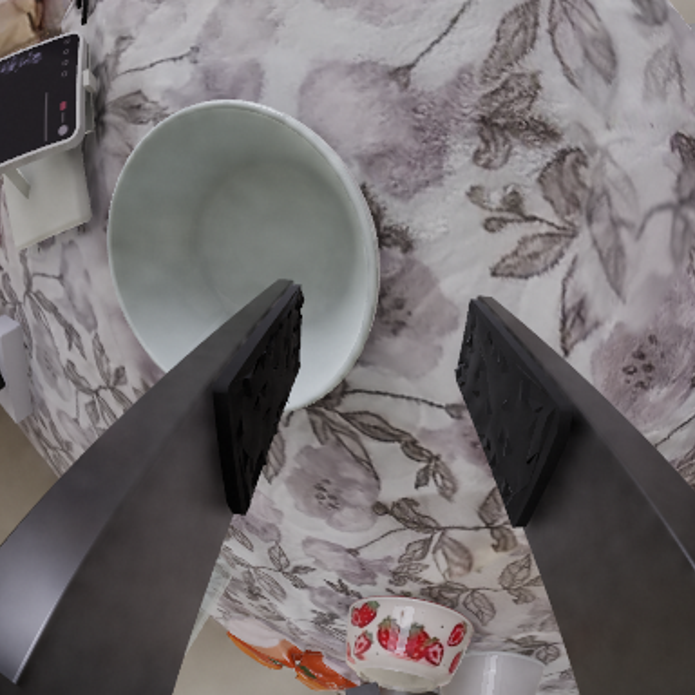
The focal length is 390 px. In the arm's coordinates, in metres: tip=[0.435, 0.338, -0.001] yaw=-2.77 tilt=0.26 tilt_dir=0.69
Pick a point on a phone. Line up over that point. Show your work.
Phone: at (40, 107)
Spot straight below the gripper: (422, 265)
Offset right in the image: about -0.207 m
Offset up in the image: about 0.084 m
Image right, in the arm's axes = (cos(yaw), sin(yaw)) = (cos(-2.77), sin(-2.77)) = (-0.932, -0.363)
Image up, in the arm's axes = (-sin(yaw), cos(yaw)) = (0.363, -0.932)
Move = offset right * image right + offset up * image up = -0.207 * (-0.932, -0.363) + 0.084 * (0.363, -0.932) = (0.223, -0.003) m
New position = tip + move = (0.435, 0.338) + (0.223, -0.003) = (0.658, 0.335) m
Length of the move = sqrt(0.223^2 + (-0.003)^2) = 0.223 m
Already lined up (within 0.02 m)? 0.223 >= 0.02, so no
